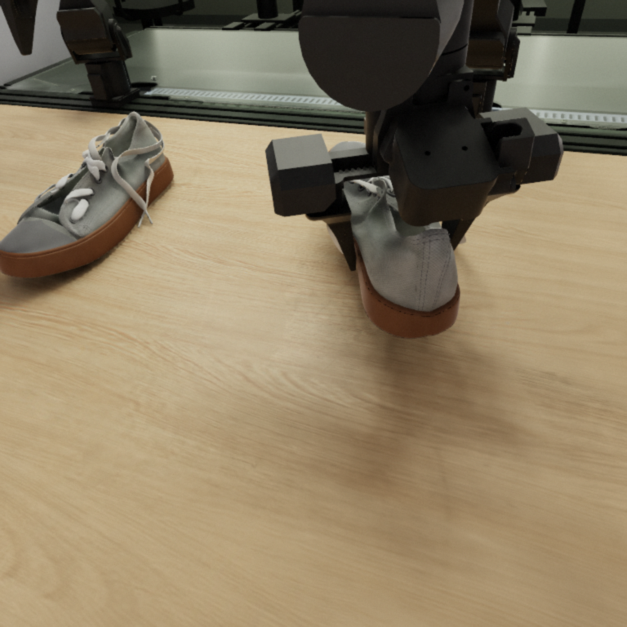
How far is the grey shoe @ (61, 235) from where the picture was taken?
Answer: ~18.6 inches.
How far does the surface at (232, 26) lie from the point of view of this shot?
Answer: ~49.0 inches.
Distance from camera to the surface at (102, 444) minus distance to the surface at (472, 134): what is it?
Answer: ~2.8 inches.
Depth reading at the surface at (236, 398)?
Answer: ~14.1 inches.
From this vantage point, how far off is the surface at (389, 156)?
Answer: ~10.9 inches.
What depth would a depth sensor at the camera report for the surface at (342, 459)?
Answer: ~12.4 inches.
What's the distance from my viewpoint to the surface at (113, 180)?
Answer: ~21.1 inches.
